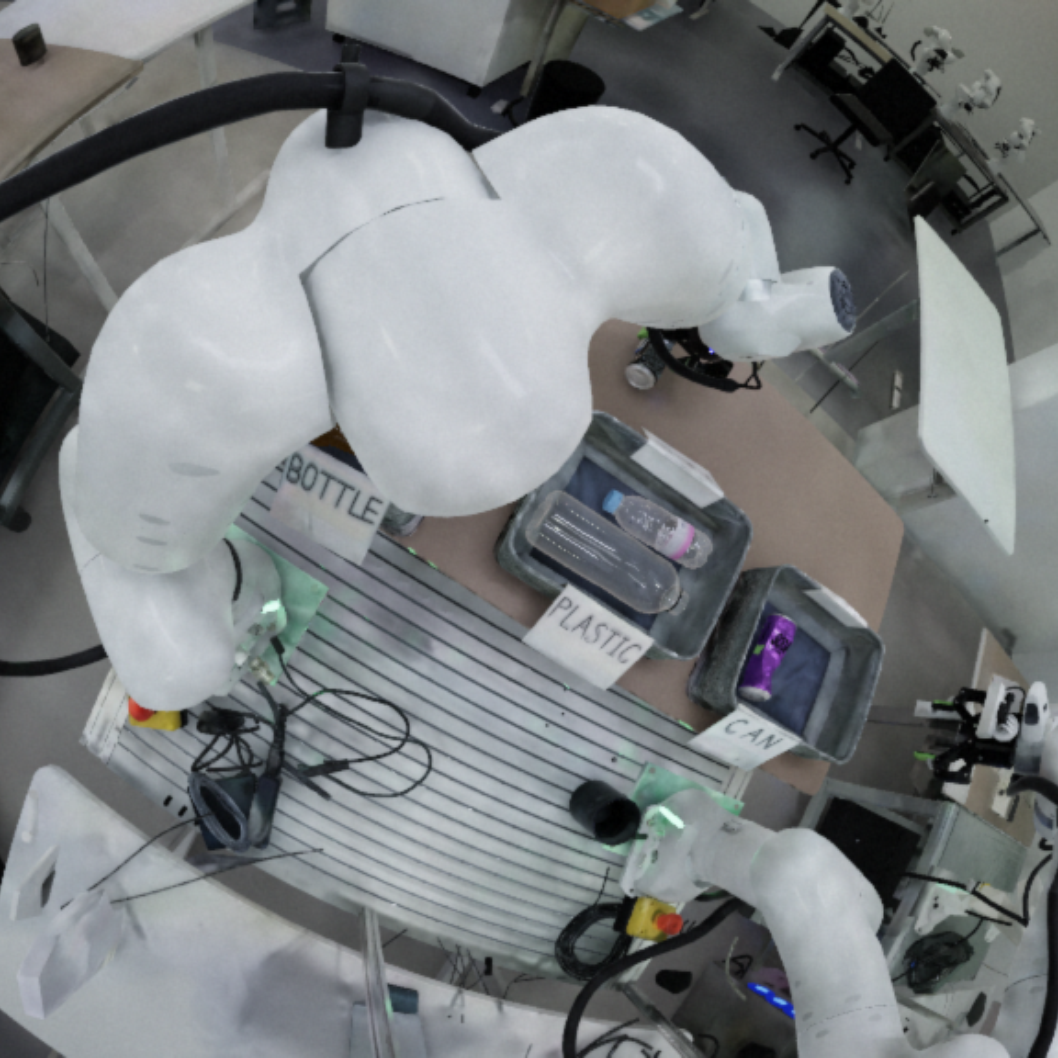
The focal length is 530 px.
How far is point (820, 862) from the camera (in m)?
0.437
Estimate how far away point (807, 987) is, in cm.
35.0
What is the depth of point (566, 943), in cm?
71.0
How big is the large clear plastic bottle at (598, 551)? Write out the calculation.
Real size ≈ 23.4 cm
Opposite edges: (536, 510), (685, 609)
Apparent size = √((685 - 536)² + (609 - 510)²) = 179 px
